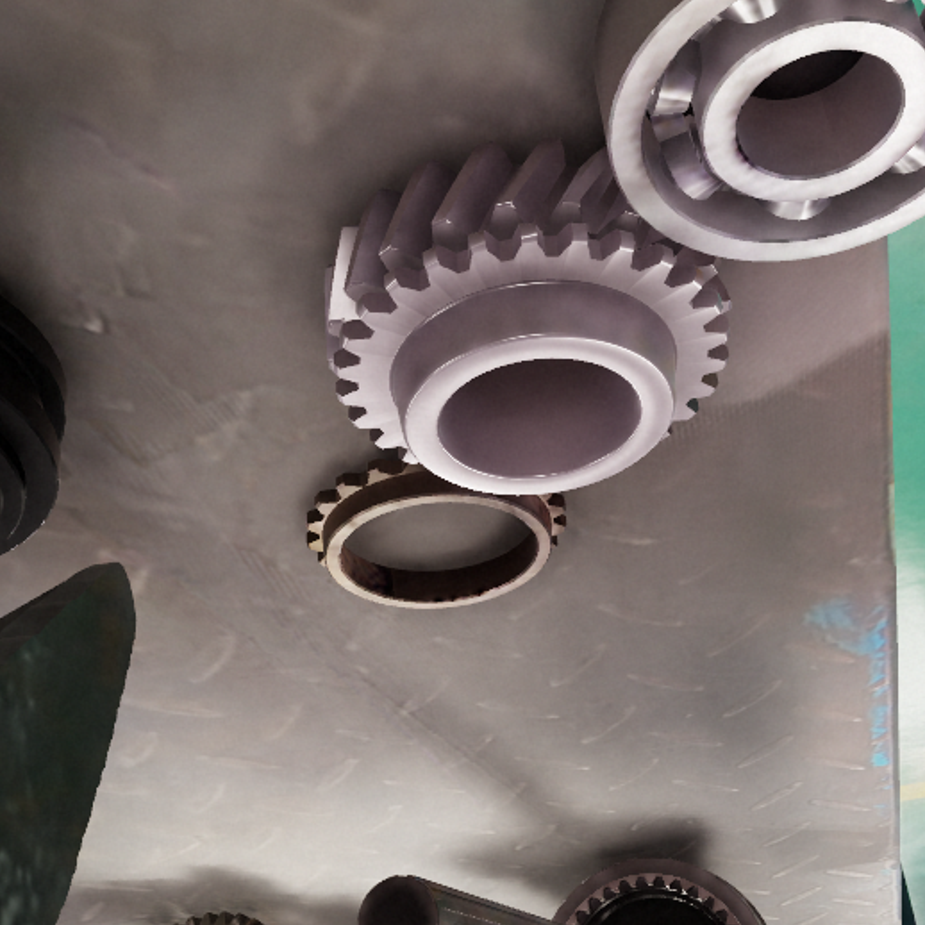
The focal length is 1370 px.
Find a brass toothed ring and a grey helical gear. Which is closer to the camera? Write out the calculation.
Brass toothed ring: at (324, 522), depth: about 25.7 cm
Grey helical gear: at (572, 347), depth: about 18.1 cm
Comparison: 18.1 < 25.7
Closer: grey helical gear
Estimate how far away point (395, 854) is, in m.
0.43
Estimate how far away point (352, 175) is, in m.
0.19
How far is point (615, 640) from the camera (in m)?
0.32
